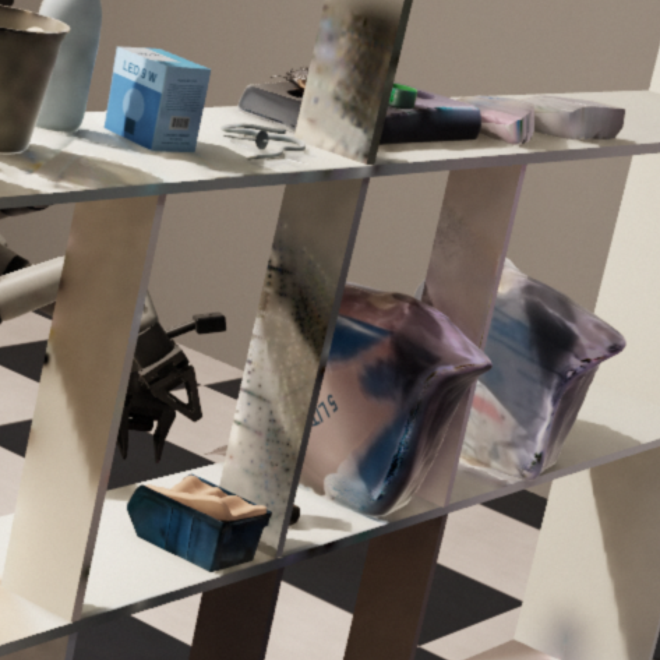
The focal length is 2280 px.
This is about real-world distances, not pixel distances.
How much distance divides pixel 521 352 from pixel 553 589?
0.929 metres

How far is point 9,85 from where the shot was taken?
257.2 cm

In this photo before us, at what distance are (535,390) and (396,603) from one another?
0.411m

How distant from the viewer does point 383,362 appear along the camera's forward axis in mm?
3337

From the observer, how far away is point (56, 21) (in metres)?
2.658

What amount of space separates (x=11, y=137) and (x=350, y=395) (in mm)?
911

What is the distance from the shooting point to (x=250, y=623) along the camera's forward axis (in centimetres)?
318.2

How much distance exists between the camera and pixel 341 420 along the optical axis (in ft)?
11.074

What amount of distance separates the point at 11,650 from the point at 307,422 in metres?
0.575

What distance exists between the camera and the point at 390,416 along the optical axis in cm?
333.1

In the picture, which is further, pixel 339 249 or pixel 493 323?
pixel 493 323

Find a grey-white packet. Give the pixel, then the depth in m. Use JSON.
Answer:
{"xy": [554, 120], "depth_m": 3.493}

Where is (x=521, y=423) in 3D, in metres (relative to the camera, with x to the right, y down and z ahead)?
(0.307, 0.150, 3.659)

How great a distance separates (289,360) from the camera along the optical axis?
10.137 feet

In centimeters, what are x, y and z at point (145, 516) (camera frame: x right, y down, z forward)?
(-24.9, 25.3, 308.8)

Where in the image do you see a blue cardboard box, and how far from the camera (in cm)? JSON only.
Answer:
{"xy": [147, 108], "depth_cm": 280.7}

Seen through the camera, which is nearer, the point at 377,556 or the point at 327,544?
the point at 327,544

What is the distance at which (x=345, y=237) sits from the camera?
9.917 feet
